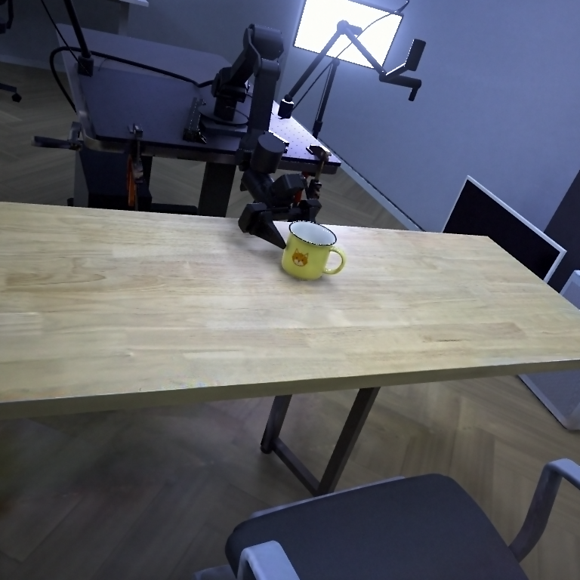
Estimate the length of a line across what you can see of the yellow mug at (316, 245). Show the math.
Real size ~ 11.7 cm
Edge pixels: (309, 280), (321, 225)
Size in the image = sqrt((321 - 309)**2 + (280 - 225)**2) = 56 px
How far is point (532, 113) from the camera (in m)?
2.479
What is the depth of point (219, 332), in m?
0.819
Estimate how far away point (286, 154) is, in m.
1.411
